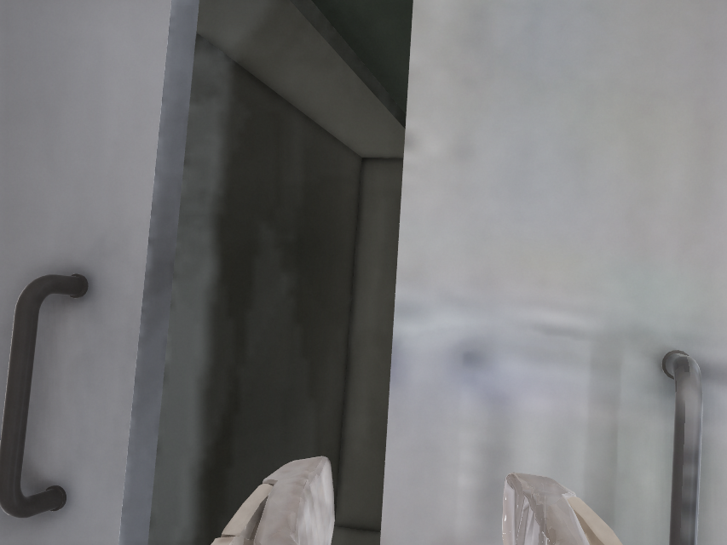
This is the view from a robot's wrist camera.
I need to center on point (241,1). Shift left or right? Left!
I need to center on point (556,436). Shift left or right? Right!
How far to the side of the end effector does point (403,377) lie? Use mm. Close to 8 mm left.
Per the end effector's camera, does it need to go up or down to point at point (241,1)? Shift up.
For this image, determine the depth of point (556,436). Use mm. Close to 241 mm.
